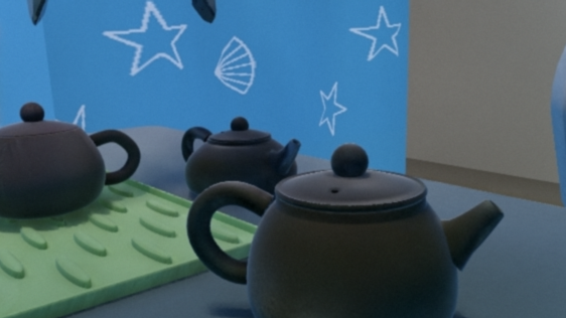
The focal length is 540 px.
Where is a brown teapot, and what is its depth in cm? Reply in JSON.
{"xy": [351, 259], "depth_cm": 16.5}
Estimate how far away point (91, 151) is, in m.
0.34
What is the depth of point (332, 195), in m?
0.18
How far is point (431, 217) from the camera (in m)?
0.18
